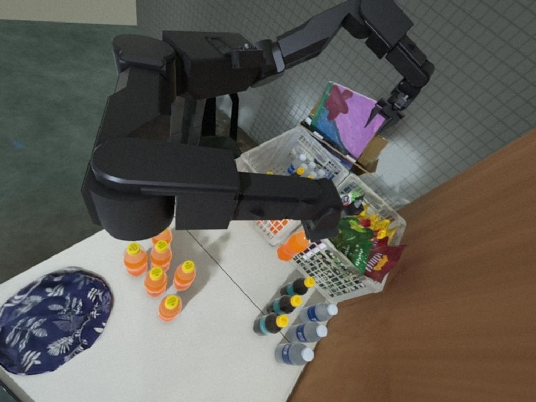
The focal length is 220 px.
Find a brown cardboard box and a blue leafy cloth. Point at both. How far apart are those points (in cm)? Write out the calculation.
Brown cardboard box: at (371, 155), depth ≈ 114.5 cm
Blue leafy cloth: at (29, 322), depth ≈ 52.0 cm
Difference in the image plane ≈ 121.0 cm
Depth difference = 114.5 - 52.0 = 62.5 cm
Straight-line distance = √(difference in the image plane² + depth difference²) = √(121.0² + 62.5²) = 136.2 cm
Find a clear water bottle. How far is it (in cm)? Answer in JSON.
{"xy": [297, 334], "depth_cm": 69.1}
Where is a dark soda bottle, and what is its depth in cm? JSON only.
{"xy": [269, 321], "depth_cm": 61.1}
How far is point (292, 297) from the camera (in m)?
0.632
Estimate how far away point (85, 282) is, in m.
0.599
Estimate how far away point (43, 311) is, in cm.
53.8
